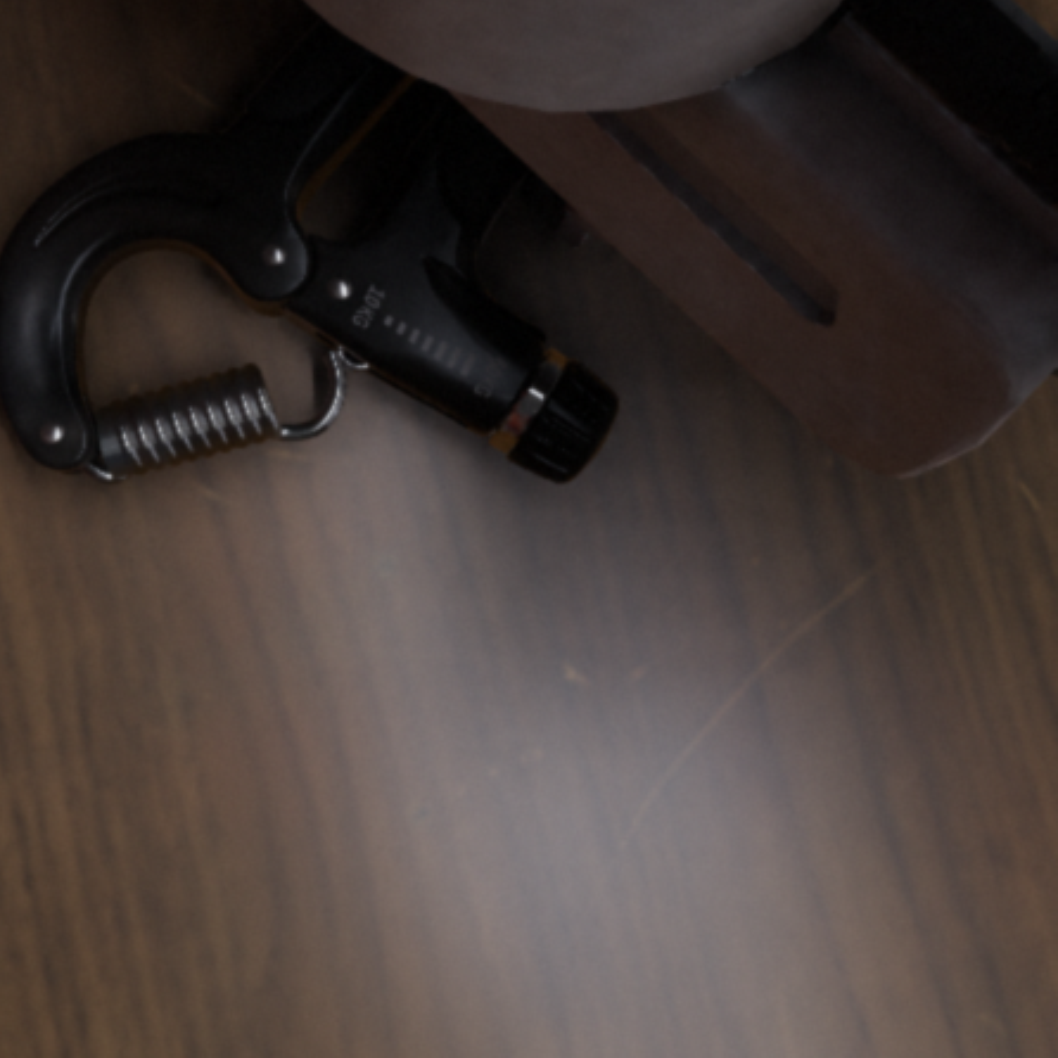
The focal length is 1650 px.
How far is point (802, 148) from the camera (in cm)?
19.0
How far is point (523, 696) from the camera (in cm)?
30.3
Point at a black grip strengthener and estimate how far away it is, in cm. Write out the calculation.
Location: (264, 169)
Edge pixels: (301, 38), (303, 440)
Size in pixels = √((303 - 301)² + (440 - 38)²) = 402 px
True size ≈ 7.1 cm
Distance = focal length × true size / size in pixels = 1650 × 7.1 / 402 = 29.1 cm
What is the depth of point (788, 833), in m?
0.305
